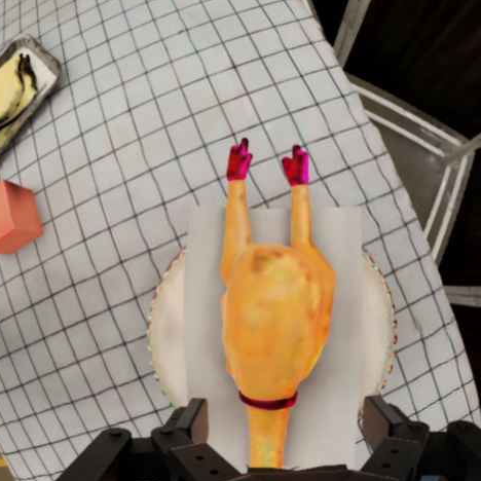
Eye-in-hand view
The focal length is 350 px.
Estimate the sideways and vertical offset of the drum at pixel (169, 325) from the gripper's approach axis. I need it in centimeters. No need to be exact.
left: 9; up: 3
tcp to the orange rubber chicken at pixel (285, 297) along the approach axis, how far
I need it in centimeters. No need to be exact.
4
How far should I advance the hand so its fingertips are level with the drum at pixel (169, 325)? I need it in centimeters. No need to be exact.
10
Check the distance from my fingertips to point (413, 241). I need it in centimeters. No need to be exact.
32
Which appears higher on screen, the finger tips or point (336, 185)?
point (336, 185)
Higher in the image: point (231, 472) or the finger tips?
the finger tips
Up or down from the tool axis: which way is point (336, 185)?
up
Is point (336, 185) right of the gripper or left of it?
right
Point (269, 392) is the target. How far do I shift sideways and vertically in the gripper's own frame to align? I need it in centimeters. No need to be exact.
left: 1; down: 1
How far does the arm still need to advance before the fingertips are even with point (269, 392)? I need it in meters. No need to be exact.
0.06
